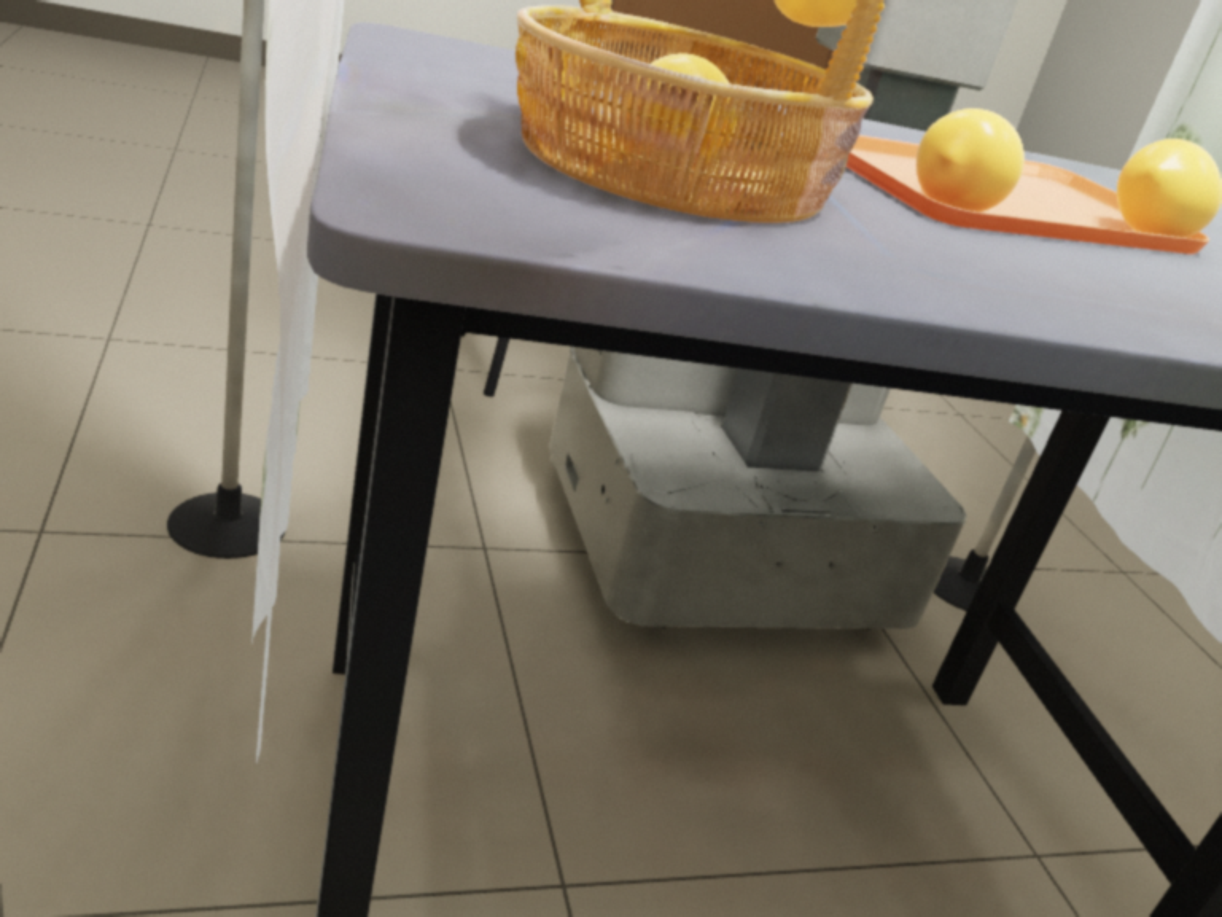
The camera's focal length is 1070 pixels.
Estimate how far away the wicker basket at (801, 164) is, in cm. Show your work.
True size: about 22.5 cm
Opposite edges: (521, 111), (865, 111)
Size in pixels = 865 - 521 = 344 px
Depth = focal length * true size / size in pixels = 1070 * 22.5 / 344 = 70.0 cm
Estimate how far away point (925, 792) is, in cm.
136.4
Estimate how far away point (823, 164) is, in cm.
70.4
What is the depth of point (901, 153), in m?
1.000
